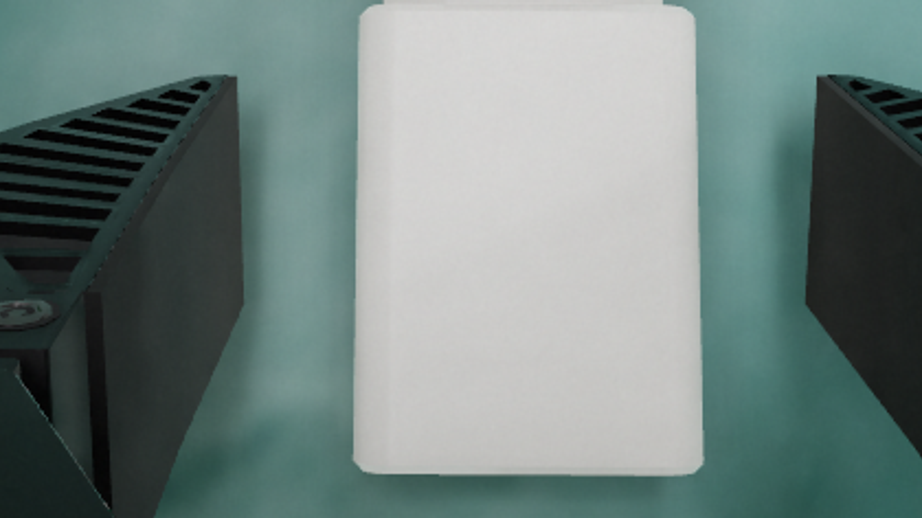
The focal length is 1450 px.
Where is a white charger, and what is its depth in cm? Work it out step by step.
Position in the image: (488, 82)
Opposite edges: (357, 102), (695, 102)
Span in pixels = 695 - 357 = 338 px
Physical span ≈ 3.8 cm
Depth = focal length × physical span / span in pixels = 1450 × 3.8 / 338 = 16.3 cm
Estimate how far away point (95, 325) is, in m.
0.099
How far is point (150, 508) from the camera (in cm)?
11.6
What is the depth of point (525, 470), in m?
0.157
